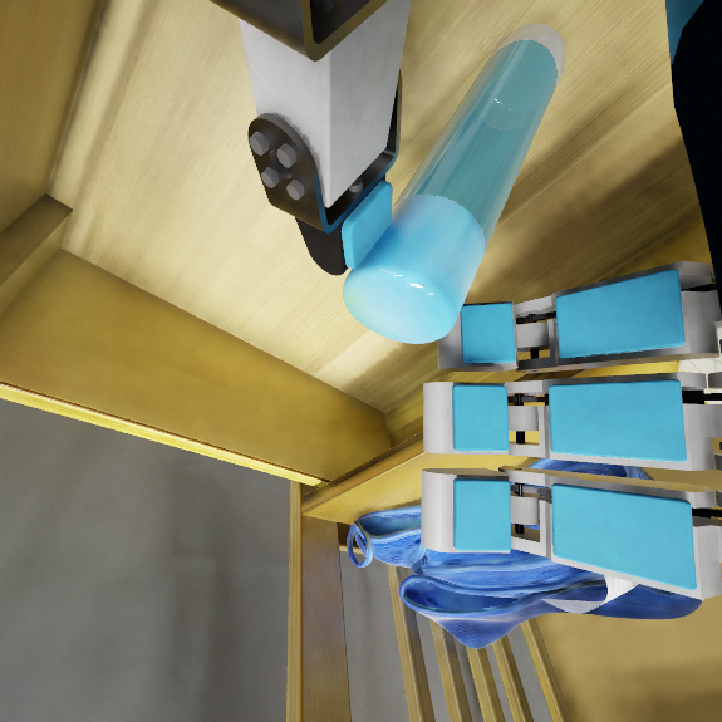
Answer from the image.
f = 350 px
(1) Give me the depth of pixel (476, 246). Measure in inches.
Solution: Roughly 4.5 inches
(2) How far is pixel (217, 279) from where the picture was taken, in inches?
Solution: Roughly 9.5 inches
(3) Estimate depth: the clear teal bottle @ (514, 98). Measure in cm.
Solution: Roughly 13.5 centimetres
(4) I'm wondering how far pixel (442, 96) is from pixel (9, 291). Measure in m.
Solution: Roughly 0.232 metres
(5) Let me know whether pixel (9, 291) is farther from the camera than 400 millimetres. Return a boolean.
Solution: False
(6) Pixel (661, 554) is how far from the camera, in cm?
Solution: Roughly 9.2 centimetres
